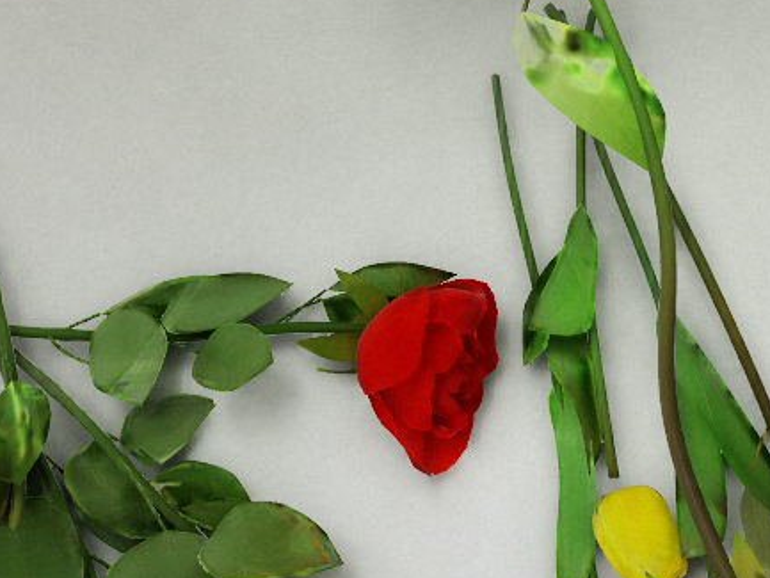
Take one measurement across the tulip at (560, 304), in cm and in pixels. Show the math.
Physical span ~ 3.0 cm
Opposite edges: (524, 308), (595, 302)
Span in pixels = sqrt((595 - 524)**2 + (308 - 302)**2) = 71 px
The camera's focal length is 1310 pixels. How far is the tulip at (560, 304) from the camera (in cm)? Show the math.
Depth = focal length * physical span / span in pixels = 1310 * 3.0 / 71 = 55.4 cm
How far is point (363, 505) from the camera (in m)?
0.55
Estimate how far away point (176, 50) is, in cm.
65.3
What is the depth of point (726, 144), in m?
0.59
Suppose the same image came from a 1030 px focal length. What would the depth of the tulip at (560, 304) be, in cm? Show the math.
Depth = focal length * physical span / span in pixels = 1030 * 3.0 / 71 = 43.5 cm
